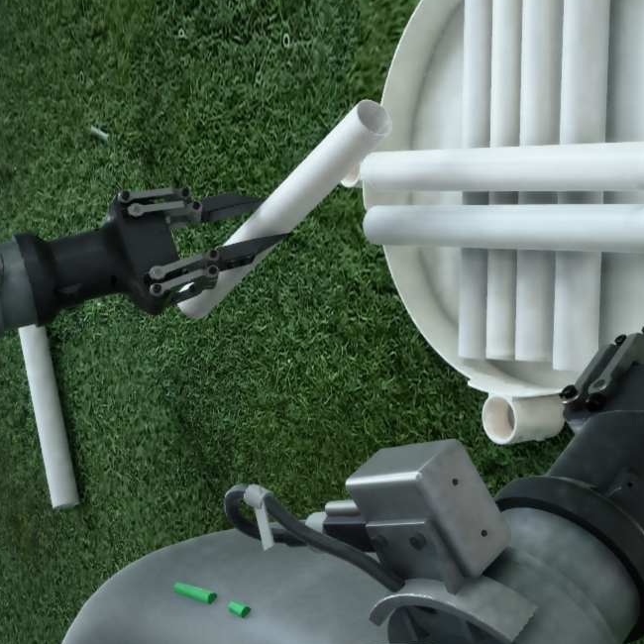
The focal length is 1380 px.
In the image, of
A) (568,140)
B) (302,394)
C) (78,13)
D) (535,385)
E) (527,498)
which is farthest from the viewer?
(78,13)

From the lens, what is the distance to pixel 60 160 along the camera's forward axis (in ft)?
5.073

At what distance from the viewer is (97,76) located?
1.476 meters

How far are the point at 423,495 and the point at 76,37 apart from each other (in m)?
1.174

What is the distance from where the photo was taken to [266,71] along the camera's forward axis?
4.058 feet

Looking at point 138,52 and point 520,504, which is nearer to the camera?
point 520,504

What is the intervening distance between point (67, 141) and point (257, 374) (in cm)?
42.5

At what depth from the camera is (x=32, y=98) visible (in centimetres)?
159.6

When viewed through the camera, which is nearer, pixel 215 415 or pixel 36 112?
pixel 215 415

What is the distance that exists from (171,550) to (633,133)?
426 mm

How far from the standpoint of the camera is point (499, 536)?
0.445 metres

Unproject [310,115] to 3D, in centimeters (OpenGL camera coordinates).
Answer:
(-1.0, 17.7, -118.6)

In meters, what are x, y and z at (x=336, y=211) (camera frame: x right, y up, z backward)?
(0.012, 0.093, -1.162)

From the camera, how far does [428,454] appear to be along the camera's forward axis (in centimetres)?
44.1

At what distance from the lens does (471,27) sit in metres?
0.969

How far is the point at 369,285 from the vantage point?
112.9 cm

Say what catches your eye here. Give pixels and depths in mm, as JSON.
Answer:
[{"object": "white tube", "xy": [564, 174], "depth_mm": 863}]

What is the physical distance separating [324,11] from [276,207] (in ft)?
0.761
